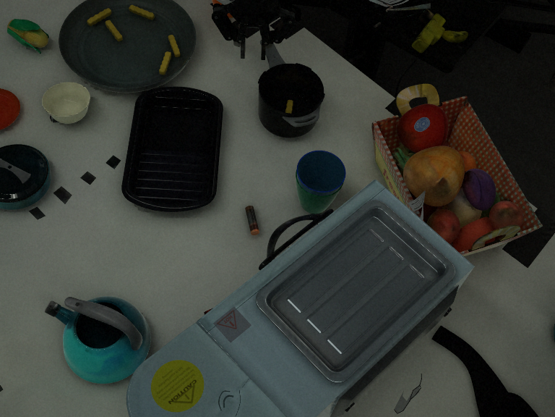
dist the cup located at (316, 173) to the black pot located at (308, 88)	18.8 centimeters
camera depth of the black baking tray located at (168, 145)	118.7 centimeters
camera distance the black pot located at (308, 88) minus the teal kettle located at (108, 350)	30.6 centimeters
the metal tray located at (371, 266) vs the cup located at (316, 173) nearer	the metal tray
